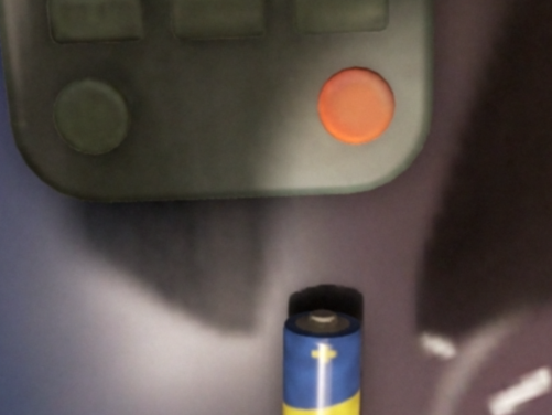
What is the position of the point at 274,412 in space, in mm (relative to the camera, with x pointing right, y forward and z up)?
(0, 137, -29)

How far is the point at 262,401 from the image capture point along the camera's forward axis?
0.137 metres

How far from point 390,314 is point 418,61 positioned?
0.041 meters

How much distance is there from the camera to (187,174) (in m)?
0.111

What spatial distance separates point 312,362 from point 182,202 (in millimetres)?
27

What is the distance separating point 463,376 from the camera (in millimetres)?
136

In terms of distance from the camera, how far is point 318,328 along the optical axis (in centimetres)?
12.6

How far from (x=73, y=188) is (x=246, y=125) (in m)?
0.021

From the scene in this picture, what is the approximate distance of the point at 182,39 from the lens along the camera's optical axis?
0.106 meters

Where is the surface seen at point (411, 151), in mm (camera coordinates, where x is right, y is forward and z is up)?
(15, 110, 6)

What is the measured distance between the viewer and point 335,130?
0.108 meters

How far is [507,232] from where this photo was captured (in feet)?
0.430

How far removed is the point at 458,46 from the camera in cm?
12.5

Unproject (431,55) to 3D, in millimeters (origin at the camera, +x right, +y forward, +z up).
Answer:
(17, 107, 17)

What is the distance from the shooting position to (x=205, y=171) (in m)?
0.111
